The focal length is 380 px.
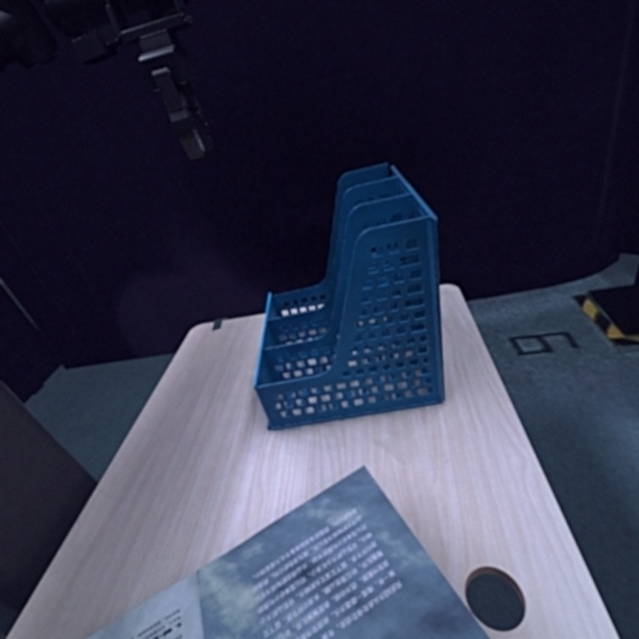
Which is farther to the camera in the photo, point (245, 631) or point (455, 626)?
point (245, 631)

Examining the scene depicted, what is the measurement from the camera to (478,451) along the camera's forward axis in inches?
18.12

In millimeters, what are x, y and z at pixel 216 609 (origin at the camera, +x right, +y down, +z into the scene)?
(-86, 243, 315)

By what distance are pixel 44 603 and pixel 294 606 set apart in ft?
1.116

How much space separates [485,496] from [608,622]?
13.1 centimetres

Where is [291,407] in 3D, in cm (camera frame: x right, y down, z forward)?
(-3.9, 12.6, 53.5)

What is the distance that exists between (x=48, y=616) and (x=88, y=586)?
4.4 centimetres

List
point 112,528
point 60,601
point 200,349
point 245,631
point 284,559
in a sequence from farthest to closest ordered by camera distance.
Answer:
1. point 200,349
2. point 112,528
3. point 60,601
4. point 284,559
5. point 245,631

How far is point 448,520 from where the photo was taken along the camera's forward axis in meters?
0.403

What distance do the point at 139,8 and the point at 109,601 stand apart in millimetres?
844

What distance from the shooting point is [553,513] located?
0.385m

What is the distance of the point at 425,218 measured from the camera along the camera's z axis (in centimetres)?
38.4

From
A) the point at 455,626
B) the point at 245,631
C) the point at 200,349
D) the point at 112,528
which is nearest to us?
the point at 455,626

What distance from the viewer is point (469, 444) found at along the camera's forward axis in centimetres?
47.0

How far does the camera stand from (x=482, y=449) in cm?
46.1

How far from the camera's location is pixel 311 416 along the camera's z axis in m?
0.546

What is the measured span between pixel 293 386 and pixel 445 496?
22.6 centimetres

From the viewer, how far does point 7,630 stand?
20.61 inches

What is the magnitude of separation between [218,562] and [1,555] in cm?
30.4

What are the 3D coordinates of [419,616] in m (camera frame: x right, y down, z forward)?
(0.071, 0.211, 0.267)

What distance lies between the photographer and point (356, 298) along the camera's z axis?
436 mm

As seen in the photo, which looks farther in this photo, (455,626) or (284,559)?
(284,559)

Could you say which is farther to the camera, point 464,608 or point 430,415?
point 430,415
